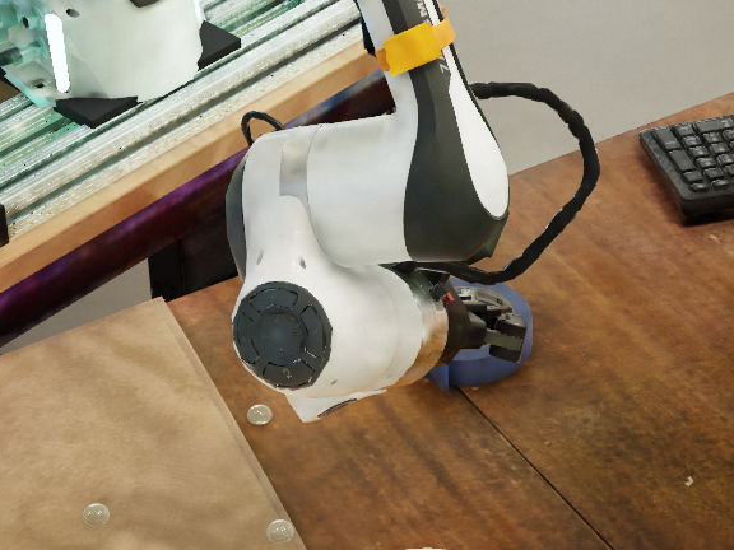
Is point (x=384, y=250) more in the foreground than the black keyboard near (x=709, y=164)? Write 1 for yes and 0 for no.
1
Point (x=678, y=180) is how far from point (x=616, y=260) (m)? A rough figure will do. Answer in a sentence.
The distance is about 0.1 m.
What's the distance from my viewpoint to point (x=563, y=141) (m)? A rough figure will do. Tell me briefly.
Depth: 3.7 m.
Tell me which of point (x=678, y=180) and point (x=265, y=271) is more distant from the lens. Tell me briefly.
point (x=678, y=180)
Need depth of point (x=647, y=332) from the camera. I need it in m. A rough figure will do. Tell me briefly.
2.1 m.
